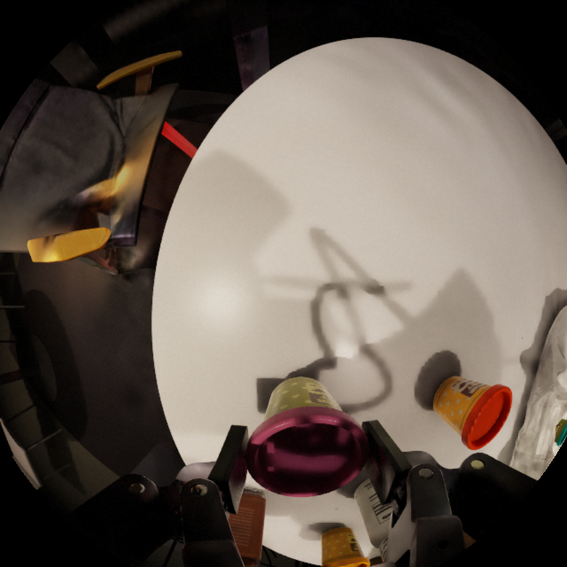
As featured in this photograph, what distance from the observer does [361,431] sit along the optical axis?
0.068m

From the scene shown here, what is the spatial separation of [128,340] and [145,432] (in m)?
0.520

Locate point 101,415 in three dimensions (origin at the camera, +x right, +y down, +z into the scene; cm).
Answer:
(-107.7, 77.8, 83.1)

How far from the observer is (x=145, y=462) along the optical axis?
1.599ft

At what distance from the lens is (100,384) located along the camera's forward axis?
0.844 m

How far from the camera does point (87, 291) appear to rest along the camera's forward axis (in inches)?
34.42

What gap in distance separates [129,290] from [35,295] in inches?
41.85

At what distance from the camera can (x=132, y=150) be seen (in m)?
0.510

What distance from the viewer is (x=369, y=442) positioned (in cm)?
7.1

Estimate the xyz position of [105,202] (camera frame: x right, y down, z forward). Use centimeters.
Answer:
(-54.5, -24.9, 49.6)

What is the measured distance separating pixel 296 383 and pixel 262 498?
129mm

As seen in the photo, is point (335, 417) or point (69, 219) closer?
point (335, 417)

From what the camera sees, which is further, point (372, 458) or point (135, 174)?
point (135, 174)

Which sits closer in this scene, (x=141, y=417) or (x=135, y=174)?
(x=135, y=174)

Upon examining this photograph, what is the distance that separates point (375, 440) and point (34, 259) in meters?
0.784

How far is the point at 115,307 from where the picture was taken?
0.869 m

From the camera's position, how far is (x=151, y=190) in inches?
35.55
